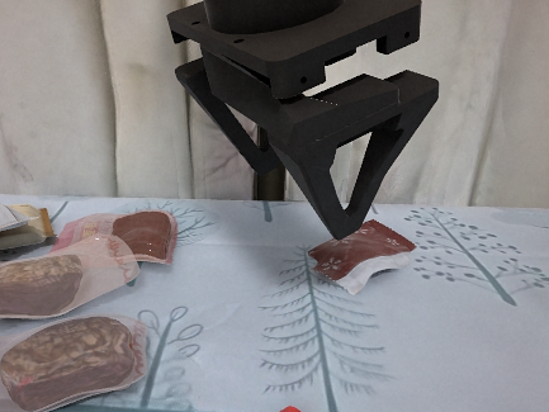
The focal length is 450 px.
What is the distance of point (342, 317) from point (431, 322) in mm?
49

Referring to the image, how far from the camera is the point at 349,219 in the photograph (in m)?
0.21

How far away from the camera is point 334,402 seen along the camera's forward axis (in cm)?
20.4

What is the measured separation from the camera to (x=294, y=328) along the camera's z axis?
24.7 cm

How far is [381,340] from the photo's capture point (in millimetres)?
243

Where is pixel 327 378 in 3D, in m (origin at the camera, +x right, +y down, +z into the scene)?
(0.025, 0.081, 0.216)

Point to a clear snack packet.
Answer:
[76,278]

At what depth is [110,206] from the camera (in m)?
0.38

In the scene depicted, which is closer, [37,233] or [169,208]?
[37,233]

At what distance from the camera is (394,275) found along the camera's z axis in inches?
11.87

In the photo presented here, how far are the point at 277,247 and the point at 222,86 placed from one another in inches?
6.35

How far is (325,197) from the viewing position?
0.19 metres

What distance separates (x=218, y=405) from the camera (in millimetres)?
198

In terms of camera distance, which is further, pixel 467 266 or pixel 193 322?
pixel 467 266

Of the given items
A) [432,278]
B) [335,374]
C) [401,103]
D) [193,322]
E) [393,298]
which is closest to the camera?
[401,103]

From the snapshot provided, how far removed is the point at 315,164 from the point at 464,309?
0.536ft

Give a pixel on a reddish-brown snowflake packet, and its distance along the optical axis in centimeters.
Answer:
(386, 249), 32.2 centimeters

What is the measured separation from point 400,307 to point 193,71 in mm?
176

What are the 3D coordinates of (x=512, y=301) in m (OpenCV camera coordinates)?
(0.142, 0.057, 0.283)
